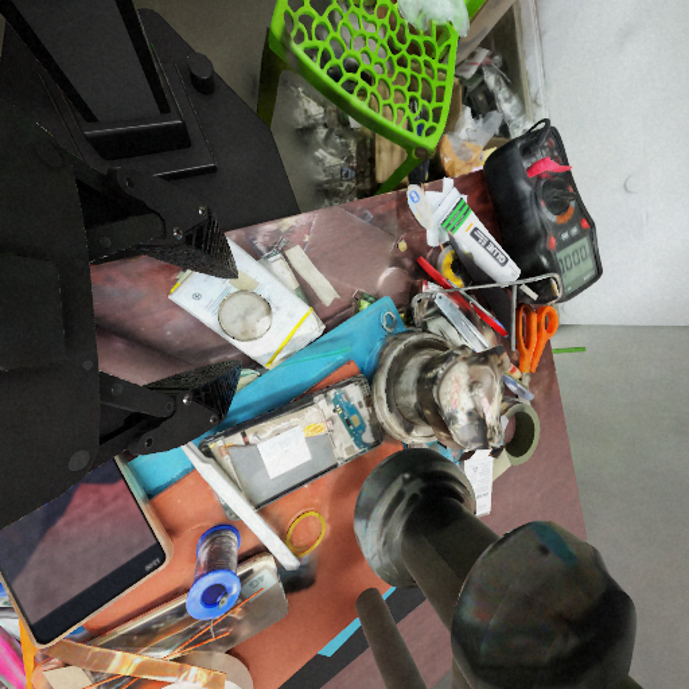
Prompt: Say which is nearer to the lens: the silver round container @ <244, 310> or the orange scissors @ <529, 349>.
Response: the silver round container

Prompt: How far are the green plastic chair @ <292, 57> and the spot at <73, 50> from each other? Report lengths in mm.
Response: 379 millimeters

Prompt: Give the depth of the solder spool @ <211, 600> relative to the camera. Report lengths in mm.
Response: 170 millimeters

Prompt: What is the distance between the camera and the opened phone @ <285, 452>? Report lengths in mm.
Response: 217 millimeters

